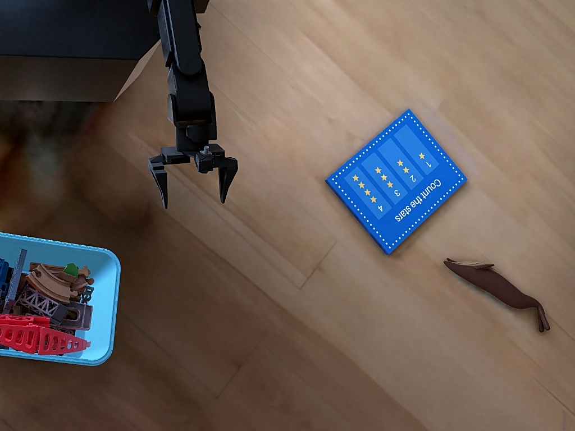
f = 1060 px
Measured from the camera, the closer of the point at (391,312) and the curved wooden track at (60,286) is the curved wooden track at (60,286).
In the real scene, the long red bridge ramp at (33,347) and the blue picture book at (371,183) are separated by eighty-nine centimetres, point to point.
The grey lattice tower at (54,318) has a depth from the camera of one hundred ninety-seven centimetres.
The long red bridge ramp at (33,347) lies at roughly one hundred eighty-eight centimetres from the camera.
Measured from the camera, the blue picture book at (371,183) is two hundred forty-three centimetres away.
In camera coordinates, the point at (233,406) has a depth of two hundred fifteen centimetres.
